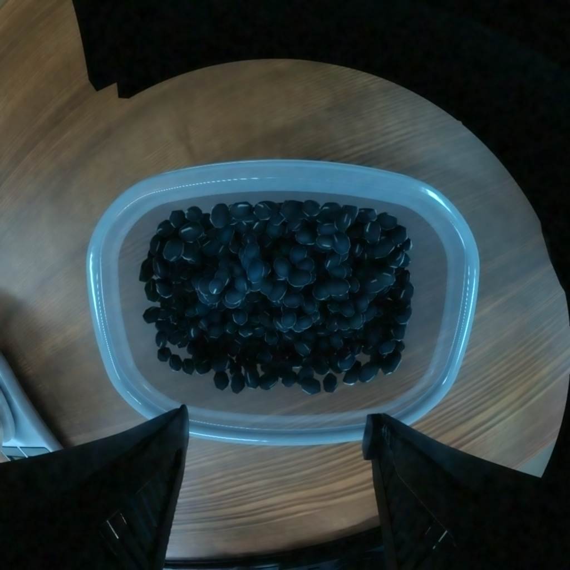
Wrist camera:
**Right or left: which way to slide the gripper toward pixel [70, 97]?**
Left

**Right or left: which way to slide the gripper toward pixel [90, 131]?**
Left

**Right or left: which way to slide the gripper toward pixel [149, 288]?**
Left

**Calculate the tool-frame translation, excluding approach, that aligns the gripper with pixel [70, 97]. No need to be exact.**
Left by 6 inches, up by 7 inches

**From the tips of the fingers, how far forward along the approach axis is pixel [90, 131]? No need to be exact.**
4 inches

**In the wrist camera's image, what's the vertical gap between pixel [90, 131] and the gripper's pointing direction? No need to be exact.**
Up by 5 inches

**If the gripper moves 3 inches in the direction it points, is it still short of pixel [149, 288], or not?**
No

